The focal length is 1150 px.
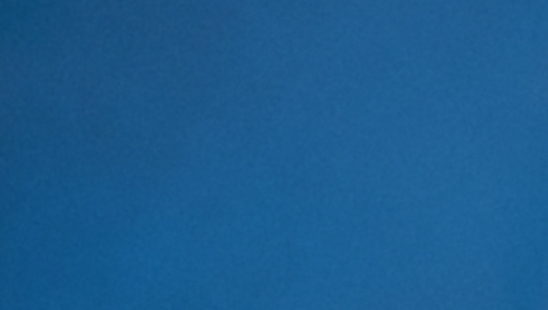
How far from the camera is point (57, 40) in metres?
0.130

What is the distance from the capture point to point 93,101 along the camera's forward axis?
13.3 centimetres

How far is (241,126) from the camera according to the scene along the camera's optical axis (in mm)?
134

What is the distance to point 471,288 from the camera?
0.143 m

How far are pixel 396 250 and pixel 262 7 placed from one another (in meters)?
0.035

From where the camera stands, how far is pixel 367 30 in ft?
0.425

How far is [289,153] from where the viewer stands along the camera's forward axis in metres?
0.136

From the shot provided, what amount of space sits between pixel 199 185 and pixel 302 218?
0.013 metres

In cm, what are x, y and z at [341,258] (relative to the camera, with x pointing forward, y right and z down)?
(14.1, 0.8, 1.3)

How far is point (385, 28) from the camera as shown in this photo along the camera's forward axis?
0.129 metres

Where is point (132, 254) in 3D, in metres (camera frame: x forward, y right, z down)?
(0.141, -0.017, 0.012)

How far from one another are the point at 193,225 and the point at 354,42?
3.0 cm

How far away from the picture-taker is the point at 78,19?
12.9cm

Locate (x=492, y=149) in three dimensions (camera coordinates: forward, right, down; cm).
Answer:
(13.5, 2.6, -0.1)

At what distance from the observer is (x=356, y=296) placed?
0.143m

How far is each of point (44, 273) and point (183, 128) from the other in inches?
1.03

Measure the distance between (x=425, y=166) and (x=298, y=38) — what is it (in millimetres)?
22
